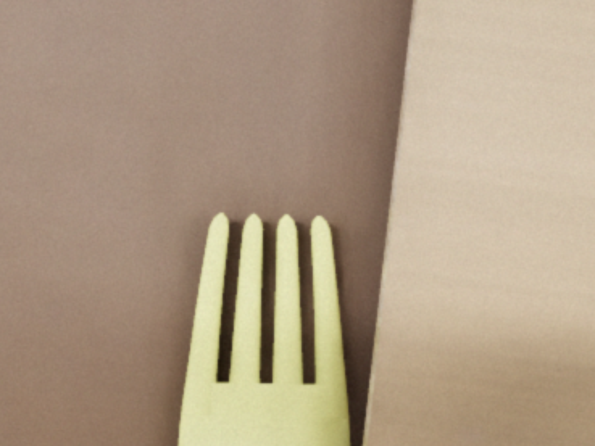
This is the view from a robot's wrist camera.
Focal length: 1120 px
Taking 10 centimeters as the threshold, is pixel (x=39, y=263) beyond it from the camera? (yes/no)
yes
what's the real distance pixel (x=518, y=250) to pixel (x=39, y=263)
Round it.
Approximately 8 centimeters.
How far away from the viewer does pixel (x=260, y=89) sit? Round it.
Depth: 18 centimeters.
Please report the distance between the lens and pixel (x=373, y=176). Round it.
That's 18 centimeters.
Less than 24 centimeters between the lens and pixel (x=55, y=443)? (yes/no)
yes
